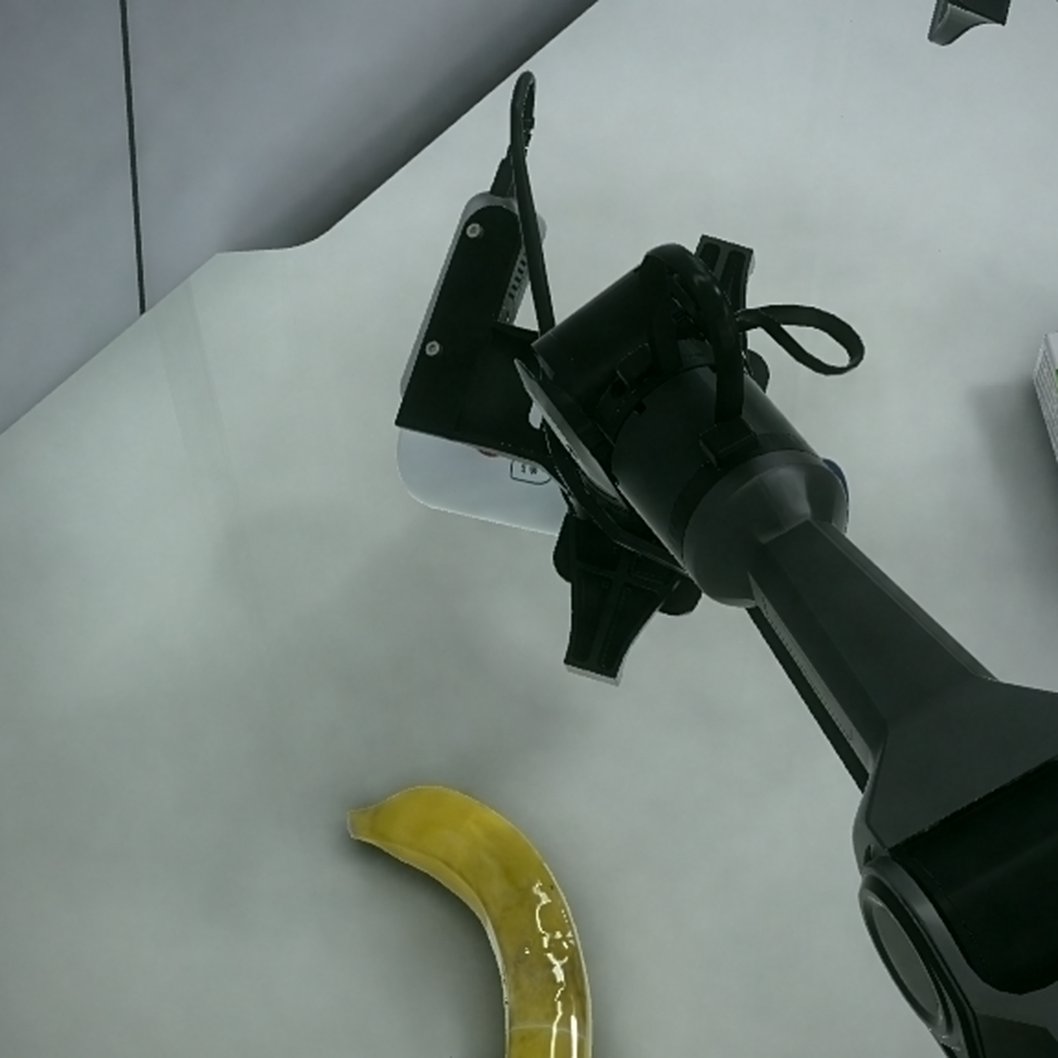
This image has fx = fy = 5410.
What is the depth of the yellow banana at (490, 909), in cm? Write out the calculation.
Physical span: about 12.6 cm
Edges: (405, 789), (591, 1051)
Span in pixels = sqrt((591 - 405)^2 + (1051 - 789)^2) = 321 px
Depth = focal length * physical span / span in pixels = 5410 * 12.6 / 321 = 212.4 cm
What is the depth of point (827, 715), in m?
1.924
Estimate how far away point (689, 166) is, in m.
2.211
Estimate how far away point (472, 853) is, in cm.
205.9
